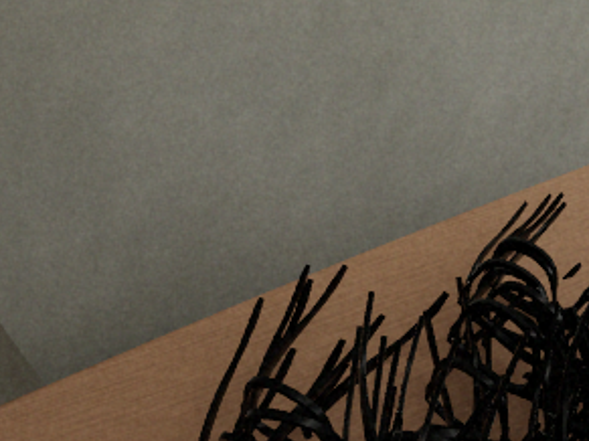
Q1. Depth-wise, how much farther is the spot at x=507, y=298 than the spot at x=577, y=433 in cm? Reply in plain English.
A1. 15.9 cm.

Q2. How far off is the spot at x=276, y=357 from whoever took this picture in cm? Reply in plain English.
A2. The depth is 29.9 cm.

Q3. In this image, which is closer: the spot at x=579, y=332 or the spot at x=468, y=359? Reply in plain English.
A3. That's the spot at x=579, y=332.

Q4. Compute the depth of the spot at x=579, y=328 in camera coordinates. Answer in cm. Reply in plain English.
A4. 19.5 cm or so.

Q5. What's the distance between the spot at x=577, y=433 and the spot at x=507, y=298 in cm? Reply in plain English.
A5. Straight line: 16.7 cm.

